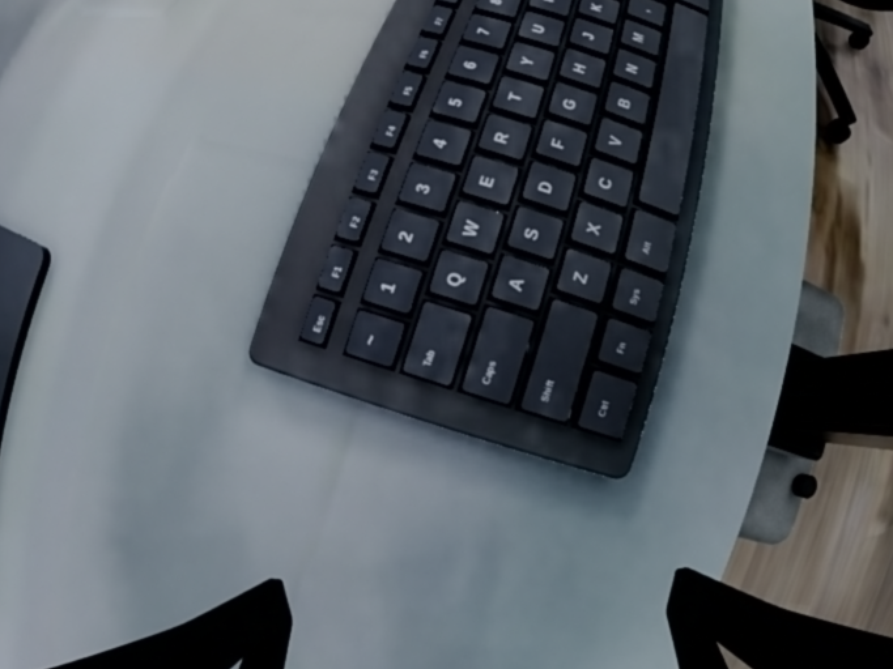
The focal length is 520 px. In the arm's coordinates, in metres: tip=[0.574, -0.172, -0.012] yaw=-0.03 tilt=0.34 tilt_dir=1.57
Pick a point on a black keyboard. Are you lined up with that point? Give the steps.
Black keyboard: pixel (454, 211)
Spot straight below the gripper: (476, 525)
Error right in the image ≈ -0.005 m
Error up in the image ≈ 0.109 m
Image right, in the arm's axes = (cos(yaw), sin(yaw)) = (cos(-0.03), sin(-0.03)) = (1.000, -0.030)
Image up, in the arm's axes = (-sin(yaw), cos(yaw)) = (0.030, 1.000)
Move = error right × image right + error up × image up = -0.005 × (1.000, -0.030) + 0.109 × (0.030, 1.000) = (-0.002, 0.109) m
New position = tip + move = (0.574, -0.172) + (-0.002, 0.109) = (0.572, -0.063) m
Distance to move = √((-0.002)² + 0.109²) = 0.109 m
Lined up (within 0.02 m)? 0.109 ≥ 0.02, so no
